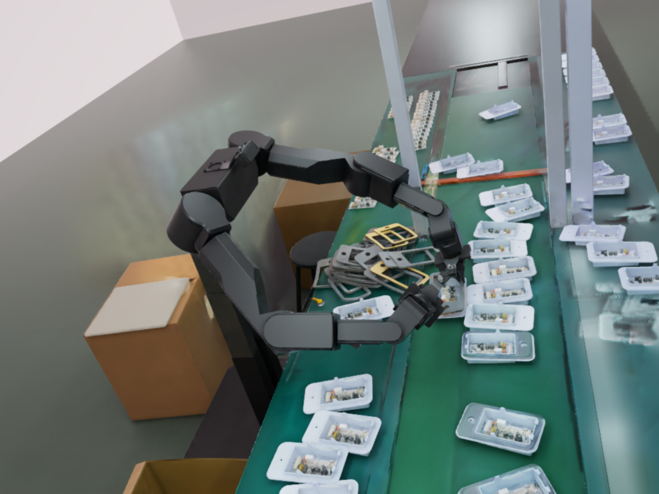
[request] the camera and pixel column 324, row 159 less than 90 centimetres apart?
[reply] nope
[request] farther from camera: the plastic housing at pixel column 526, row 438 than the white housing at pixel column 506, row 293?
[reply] nope
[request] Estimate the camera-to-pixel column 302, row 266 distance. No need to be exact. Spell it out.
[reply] two hundred sixty-seven centimetres
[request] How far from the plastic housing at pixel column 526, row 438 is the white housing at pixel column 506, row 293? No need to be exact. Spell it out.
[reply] fifty-one centimetres
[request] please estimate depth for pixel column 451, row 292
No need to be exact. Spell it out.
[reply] one hundred seventy-seven centimetres
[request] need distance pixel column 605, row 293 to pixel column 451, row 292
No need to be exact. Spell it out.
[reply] forty-one centimetres
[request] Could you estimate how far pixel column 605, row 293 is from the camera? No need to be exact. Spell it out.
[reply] one hundred sixty-four centimetres
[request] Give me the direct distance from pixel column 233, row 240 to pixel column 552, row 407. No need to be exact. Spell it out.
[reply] eighty-five centimetres
